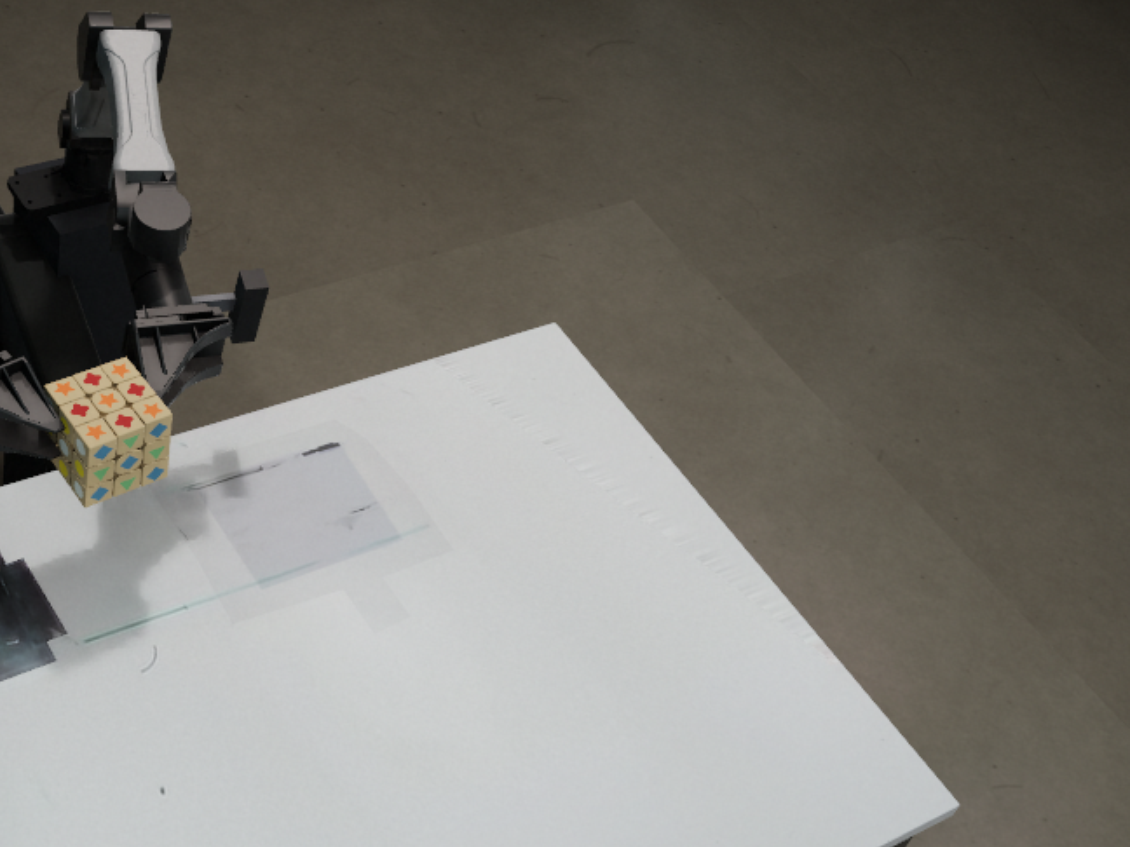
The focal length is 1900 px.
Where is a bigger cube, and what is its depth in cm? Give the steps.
Position in the image: (102, 399)
Opposite edges: (88, 369), (130, 489)
Size in pixels = √((130 − 88)² + (489 − 369)²) = 127 px
Physical size ≈ 12.2 cm
Depth = focal length × physical size ÷ size in pixels = 1900 × 12.2 ÷ 127 = 182.5 cm
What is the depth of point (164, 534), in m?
1.990
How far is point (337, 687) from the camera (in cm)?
189.9
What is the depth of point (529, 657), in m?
1.973
